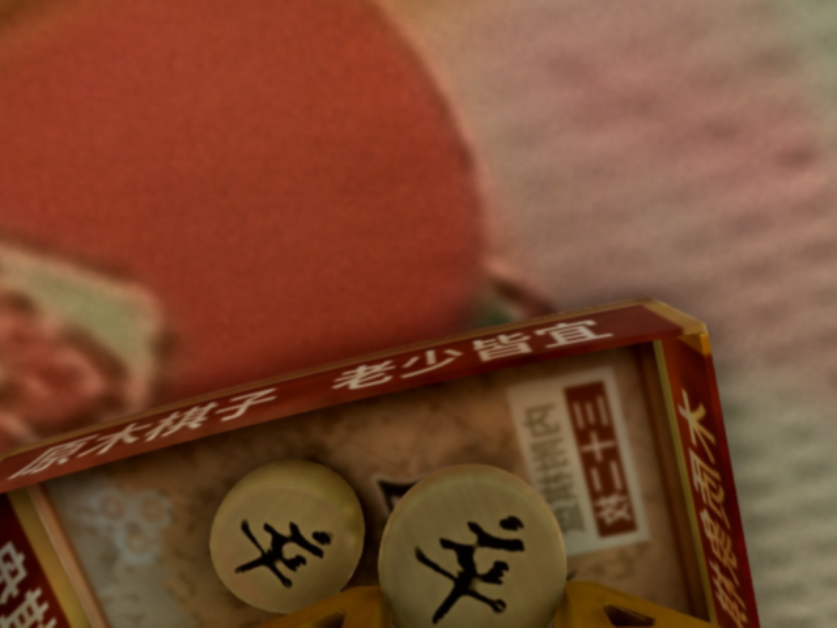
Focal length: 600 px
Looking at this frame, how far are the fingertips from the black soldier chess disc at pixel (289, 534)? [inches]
1.4 in
